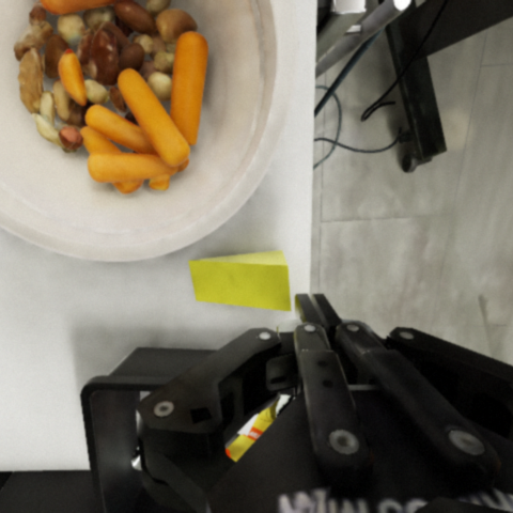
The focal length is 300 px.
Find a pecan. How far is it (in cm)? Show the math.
Location: (103, 50)
Edge pixels: (78, 58), (118, 56)
Apparent size = √((118 - 78)² + (58 - 56)²) = 40 px
Actual size ≈ 1.9 cm
Depth = focal length · actual size / apparent size = 300 · 1.9 / 40 = 14.2 cm
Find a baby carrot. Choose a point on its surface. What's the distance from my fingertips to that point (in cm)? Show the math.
Where the fingertips would meet: pixel (307, 310), depth ≈ 16.7 cm
Baby carrot: pixel (123, 170), depth ≈ 15.1 cm
Ahead = object depth - fingertip depth = 15.1 - 16.7 = -1.6 cm
Right of the fingertips ≈ -9.5 cm
Down from the fingertips ≈ -7.2 cm
Distance = √(ahead² + right² + down²) = √((-1.6)² + (-9.5)² + (-7.2)²) = 12.0 cm
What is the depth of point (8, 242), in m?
0.193
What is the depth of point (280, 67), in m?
0.111
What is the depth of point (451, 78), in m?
0.911
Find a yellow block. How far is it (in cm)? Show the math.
Location: (252, 289)
Edge pixels: (237, 255), (242, 305)
Apparent size = √((242 - 237)² + (305 - 255)²) = 50 px
Actual size ≈ 3.2 cm
Depth = focal length · actual size / apparent size = 300 · 3.2 / 50 = 19.2 cm
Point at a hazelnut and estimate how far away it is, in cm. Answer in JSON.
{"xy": [162, 92], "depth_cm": 15.3}
